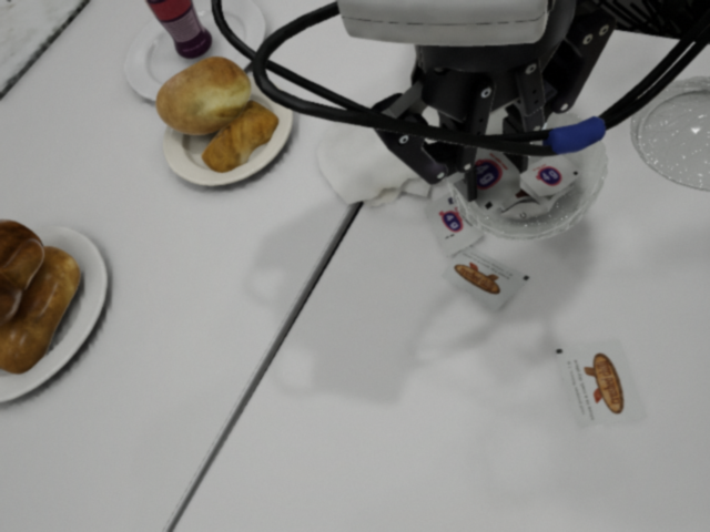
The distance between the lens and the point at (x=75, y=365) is 19.4 inches.
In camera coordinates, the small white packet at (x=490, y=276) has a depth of 17.4 inches.
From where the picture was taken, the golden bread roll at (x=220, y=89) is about 20.8 inches away.
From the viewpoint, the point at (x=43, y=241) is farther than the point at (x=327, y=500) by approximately 6.6 inches.
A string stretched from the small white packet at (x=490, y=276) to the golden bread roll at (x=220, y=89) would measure 12.7 inches.
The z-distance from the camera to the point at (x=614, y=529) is 13.6 inches.
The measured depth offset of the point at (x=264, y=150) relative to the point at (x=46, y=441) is 3.6 inches.
